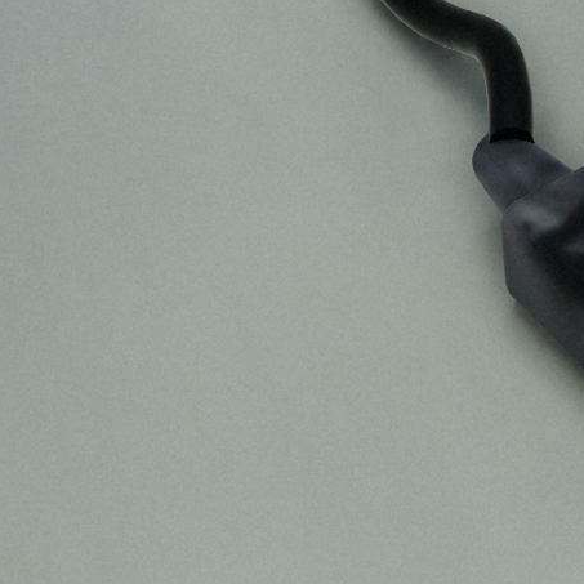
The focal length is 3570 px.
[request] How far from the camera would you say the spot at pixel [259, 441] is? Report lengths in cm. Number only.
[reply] 54.3
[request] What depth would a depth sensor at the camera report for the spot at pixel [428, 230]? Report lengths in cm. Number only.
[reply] 57.1
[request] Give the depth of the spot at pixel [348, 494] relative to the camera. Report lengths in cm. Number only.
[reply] 53.4
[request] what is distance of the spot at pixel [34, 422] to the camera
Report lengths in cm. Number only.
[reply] 55.1
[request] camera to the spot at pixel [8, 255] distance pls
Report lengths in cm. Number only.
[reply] 57.7
